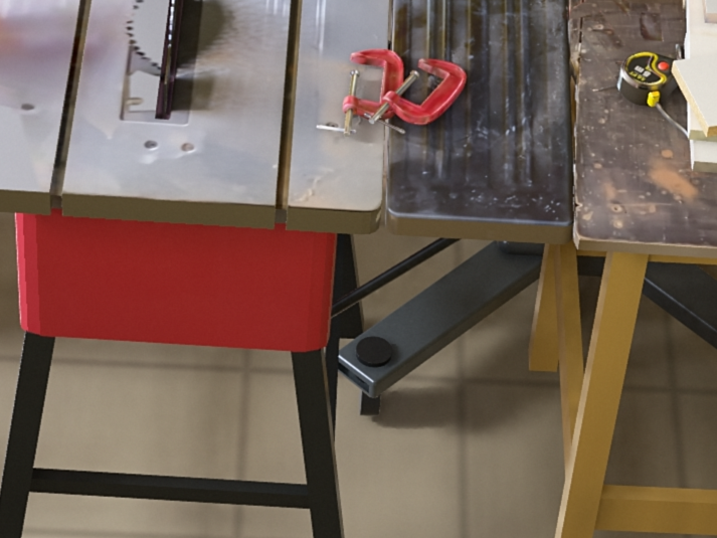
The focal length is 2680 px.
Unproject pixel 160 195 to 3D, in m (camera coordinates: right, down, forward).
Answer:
(-0.240, -0.089, 3.246)

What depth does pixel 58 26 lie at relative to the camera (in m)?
3.446

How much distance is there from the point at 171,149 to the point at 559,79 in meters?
0.514

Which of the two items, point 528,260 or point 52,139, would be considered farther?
point 528,260

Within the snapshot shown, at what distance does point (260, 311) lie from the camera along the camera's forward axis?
3485 mm

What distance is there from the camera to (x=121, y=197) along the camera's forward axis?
10.634 ft

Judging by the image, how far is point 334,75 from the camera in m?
3.413

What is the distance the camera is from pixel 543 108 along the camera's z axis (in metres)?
3.396

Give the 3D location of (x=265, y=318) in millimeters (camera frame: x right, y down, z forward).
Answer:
(-121, 64, 3494)

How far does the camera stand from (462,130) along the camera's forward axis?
3359 millimetres

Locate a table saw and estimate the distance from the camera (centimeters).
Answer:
(148, 75), 339.2 centimeters

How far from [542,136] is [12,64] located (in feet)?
2.214

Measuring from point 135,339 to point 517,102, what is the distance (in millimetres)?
596

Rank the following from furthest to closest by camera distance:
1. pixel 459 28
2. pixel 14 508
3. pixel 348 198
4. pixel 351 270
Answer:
1. pixel 351 270
2. pixel 14 508
3. pixel 459 28
4. pixel 348 198

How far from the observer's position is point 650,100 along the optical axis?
11.110 ft

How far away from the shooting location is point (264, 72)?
3.409m

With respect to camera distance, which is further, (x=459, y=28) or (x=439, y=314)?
(x=439, y=314)

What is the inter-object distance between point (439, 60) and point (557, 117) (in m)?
0.169
